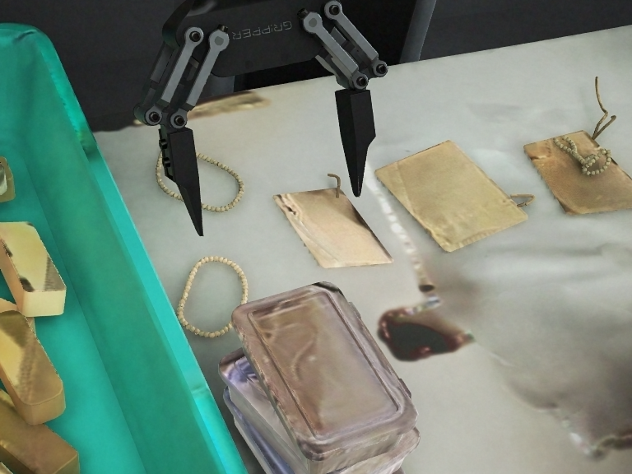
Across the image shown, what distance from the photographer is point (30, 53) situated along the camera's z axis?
0.876 m

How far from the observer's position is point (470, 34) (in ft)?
7.642

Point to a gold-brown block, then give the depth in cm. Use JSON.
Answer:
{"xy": [31, 367], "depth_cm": 72.2}

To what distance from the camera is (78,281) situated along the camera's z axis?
0.815m

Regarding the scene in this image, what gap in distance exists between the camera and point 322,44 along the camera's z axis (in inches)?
25.59

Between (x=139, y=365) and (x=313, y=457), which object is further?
(x=139, y=365)

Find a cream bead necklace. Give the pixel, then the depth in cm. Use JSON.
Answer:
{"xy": [234, 266], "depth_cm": 85.2}

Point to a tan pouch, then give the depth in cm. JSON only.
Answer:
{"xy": [613, 195], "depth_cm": 93.7}

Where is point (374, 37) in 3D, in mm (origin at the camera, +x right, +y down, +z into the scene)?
(51, -175, 1080)

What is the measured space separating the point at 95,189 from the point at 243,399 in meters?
0.172

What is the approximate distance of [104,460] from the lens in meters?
0.727

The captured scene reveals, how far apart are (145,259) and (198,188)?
0.320 feet

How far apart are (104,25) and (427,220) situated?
1.447m

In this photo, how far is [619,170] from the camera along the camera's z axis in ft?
3.144

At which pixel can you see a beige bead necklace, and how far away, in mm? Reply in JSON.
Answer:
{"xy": [587, 163], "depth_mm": 947}

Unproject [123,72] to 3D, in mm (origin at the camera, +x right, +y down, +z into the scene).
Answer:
(-332, -283, 2124)

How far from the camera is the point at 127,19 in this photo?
224.4 centimetres

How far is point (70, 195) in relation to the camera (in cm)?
81.7

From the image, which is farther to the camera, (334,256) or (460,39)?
(460,39)

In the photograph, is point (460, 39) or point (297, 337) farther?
point (460, 39)

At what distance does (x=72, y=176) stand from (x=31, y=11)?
151.0 cm
